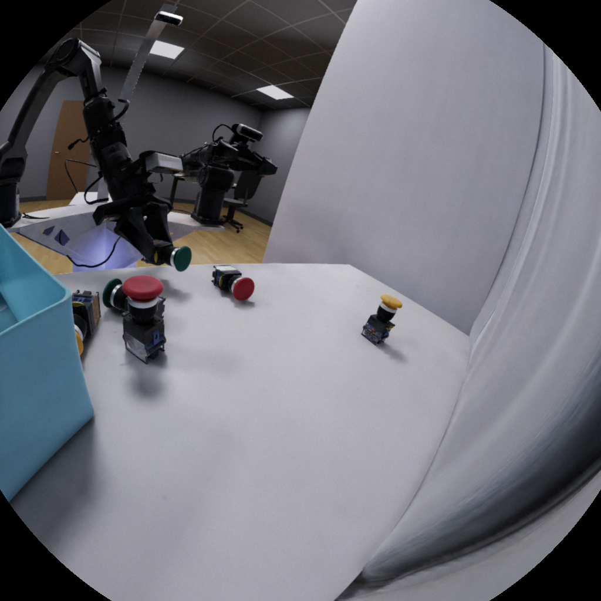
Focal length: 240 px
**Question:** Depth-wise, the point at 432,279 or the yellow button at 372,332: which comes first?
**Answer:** The yellow button at 372,332

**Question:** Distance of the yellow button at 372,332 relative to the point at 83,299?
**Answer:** 39.5 centimeters

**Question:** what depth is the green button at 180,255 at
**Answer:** 30.3 centimeters

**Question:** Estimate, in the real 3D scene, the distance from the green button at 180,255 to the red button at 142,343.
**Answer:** 15.5 centimeters

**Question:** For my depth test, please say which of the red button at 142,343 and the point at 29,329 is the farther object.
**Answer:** The red button at 142,343

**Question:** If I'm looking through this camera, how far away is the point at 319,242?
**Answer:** 90.5 centimeters

